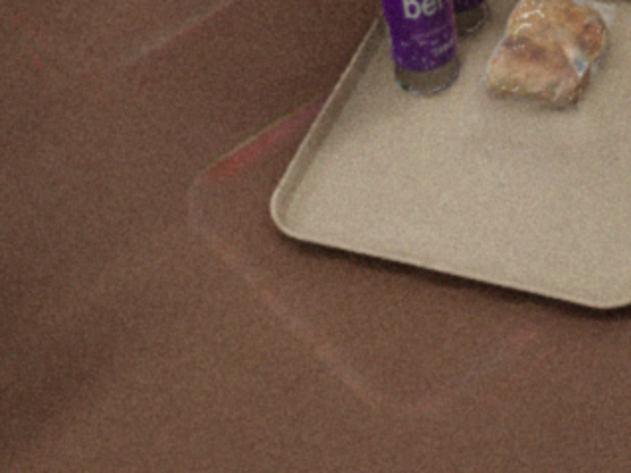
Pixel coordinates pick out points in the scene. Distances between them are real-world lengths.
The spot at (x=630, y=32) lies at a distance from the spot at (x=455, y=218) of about 21.1 cm.
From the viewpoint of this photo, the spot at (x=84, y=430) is 93.4 cm away.
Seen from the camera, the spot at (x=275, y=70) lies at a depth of 112.1 cm.
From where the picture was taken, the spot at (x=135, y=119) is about 111.1 cm away.
